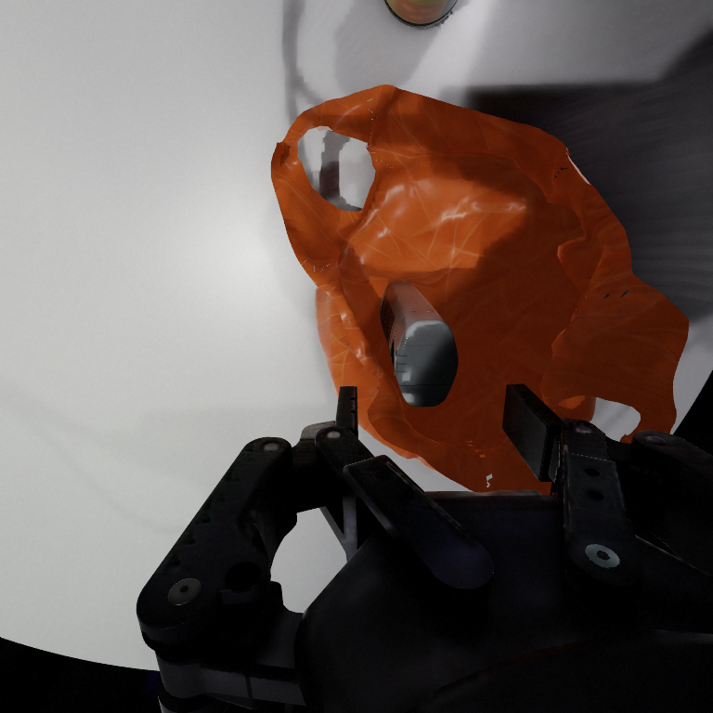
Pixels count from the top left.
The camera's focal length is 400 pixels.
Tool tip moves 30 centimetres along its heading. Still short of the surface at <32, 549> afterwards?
no
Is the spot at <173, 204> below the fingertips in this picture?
no
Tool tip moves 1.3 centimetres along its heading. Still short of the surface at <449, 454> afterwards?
yes
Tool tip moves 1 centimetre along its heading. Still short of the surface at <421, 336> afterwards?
yes
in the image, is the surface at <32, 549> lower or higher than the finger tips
lower
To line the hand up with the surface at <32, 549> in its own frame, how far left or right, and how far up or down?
33.9 centimetres to the left / 22.3 centimetres down
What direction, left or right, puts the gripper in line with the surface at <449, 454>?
right
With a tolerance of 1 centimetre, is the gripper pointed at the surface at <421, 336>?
no
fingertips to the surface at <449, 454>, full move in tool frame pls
1.9 centimetres to the right / 4.3 centimetres down / 2.6 centimetres forward
